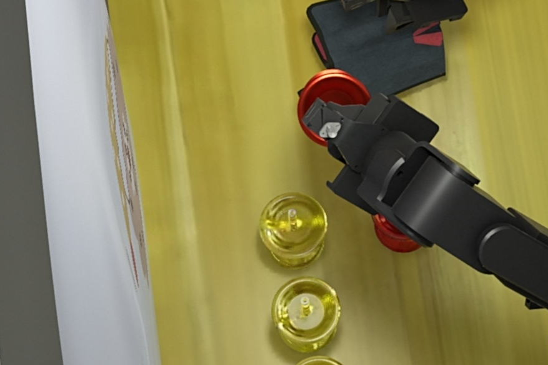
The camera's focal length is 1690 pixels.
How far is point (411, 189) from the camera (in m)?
1.44
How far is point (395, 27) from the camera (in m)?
1.81
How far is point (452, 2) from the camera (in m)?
1.76
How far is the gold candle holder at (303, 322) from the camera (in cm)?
178.8
